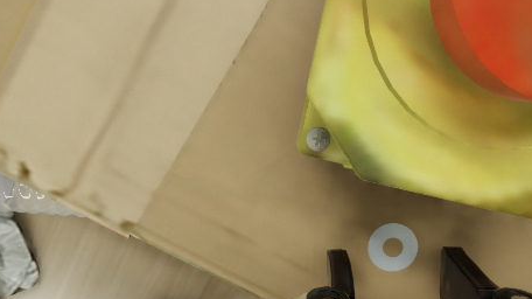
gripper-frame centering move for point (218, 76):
left 2.5 inches; up 2.8 inches
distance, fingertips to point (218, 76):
3.8 inches
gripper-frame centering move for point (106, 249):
left 8.8 inches; down 3.9 inches
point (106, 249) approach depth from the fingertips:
10.3 inches
